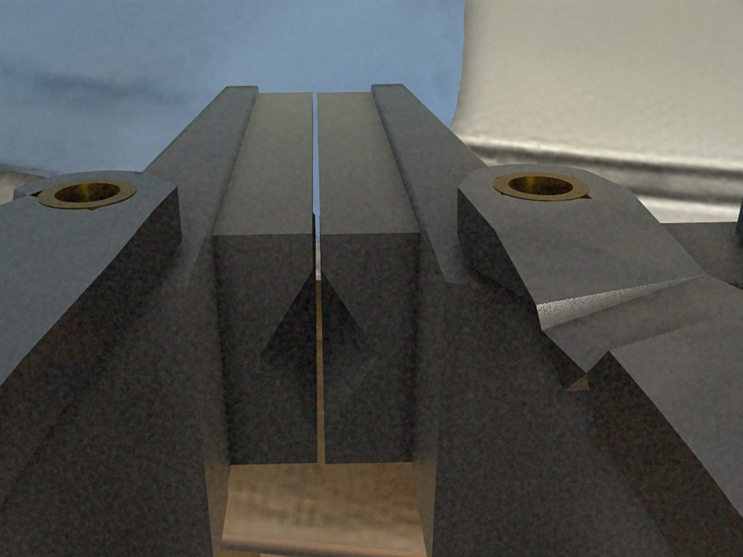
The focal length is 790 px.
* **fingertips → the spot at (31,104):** 9.8 cm
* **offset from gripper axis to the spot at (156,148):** 3.5 cm left; 1.3 cm down
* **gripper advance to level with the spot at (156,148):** 6.4 cm
